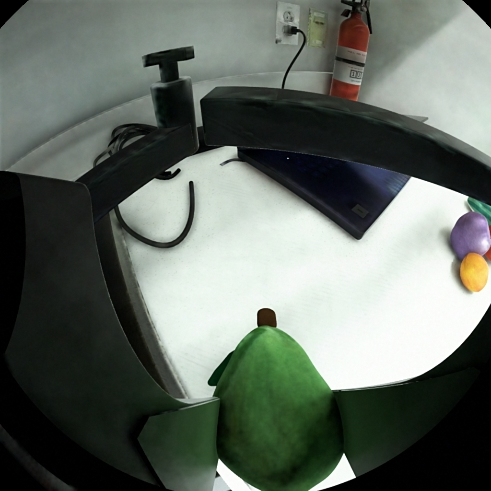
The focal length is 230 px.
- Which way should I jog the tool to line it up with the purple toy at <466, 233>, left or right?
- Right for the purple toy at <466, 233>.
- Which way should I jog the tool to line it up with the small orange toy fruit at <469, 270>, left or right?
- Right for the small orange toy fruit at <469, 270>.
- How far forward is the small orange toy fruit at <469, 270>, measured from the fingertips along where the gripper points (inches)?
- That'd be 3.6 in.
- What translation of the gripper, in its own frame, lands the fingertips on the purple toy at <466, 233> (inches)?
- Move the gripper 11.3 in right, 3.3 in up and 4.6 in forward.
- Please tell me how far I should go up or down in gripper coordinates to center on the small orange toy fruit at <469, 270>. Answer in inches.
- It's 1.5 in up in the gripper's frame.
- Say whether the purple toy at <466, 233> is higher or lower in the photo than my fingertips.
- In the photo, the purple toy at <466, 233> appears higher than the fingertips.
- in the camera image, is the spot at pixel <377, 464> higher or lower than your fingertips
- The spot at pixel <377, 464> is lower in the camera image.
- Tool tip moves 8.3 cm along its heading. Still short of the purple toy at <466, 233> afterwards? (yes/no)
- Yes.
